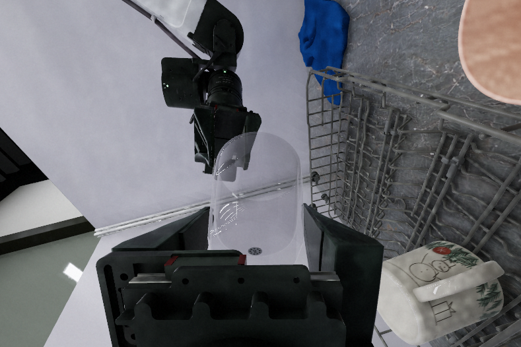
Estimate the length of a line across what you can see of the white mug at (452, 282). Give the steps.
True size: about 16.0 cm
Edge pixels: (378, 312), (498, 265)
Size in the image = sqrt((498 - 378)^2 + (312 - 265)^2) = 129 px
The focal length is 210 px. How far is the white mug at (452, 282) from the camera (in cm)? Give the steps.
Depth = focal length * true size / size in the image = 210 * 16.0 / 129 = 26.0 cm
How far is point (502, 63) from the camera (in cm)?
12.2
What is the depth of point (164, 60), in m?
0.314
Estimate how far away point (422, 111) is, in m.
0.304
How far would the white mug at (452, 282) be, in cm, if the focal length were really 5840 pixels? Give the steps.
Depth = focal length * true size / size in the image = 5840 * 16.0 / 129 = 724.3 cm
